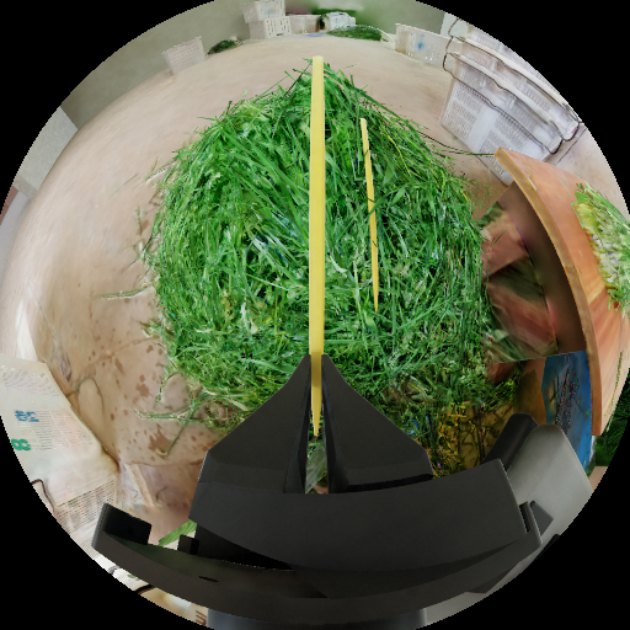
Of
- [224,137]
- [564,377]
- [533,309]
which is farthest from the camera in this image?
[564,377]

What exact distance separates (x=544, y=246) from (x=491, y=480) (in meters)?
0.356

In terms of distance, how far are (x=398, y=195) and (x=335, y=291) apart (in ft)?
0.475

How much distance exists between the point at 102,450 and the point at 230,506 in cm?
70.5

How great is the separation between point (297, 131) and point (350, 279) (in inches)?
8.04

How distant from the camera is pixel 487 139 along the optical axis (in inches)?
17.88

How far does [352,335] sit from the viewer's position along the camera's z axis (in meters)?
0.335

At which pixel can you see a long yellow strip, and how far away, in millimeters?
(318, 87), 84 millimeters

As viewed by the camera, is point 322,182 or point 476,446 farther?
point 476,446

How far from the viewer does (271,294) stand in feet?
1.028

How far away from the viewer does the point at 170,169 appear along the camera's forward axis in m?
0.558

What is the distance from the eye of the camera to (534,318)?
24.6cm

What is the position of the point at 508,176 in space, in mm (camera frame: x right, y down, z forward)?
(668, -477, 475)

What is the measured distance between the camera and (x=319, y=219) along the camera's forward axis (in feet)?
0.329

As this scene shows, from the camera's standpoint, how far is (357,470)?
3.7cm

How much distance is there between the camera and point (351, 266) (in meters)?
0.281

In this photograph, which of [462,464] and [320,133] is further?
[462,464]

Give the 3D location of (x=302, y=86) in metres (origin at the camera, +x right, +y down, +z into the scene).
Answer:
(-0.018, -0.320, 0.204)
